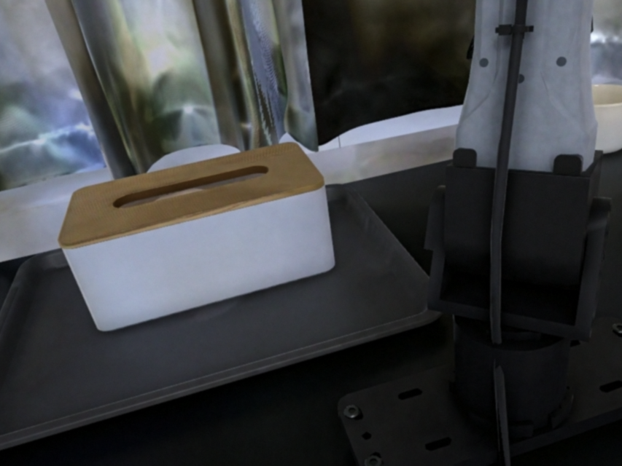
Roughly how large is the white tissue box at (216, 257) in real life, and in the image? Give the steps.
True size ≈ 21.4 cm
Edge pixels: (81, 291), (330, 230)
Size in the image = √((330 - 81)² + (291 - 230)²) = 256 px
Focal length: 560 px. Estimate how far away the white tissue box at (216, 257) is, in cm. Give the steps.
Depth = focal length × true size / size in the image = 560 × 21.4 / 256 = 46.8 cm
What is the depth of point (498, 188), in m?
0.262
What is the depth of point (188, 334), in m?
0.464
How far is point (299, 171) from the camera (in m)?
0.502
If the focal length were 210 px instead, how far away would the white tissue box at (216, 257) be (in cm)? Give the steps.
Depth = focal length × true size / size in the image = 210 × 21.4 / 256 = 17.6 cm
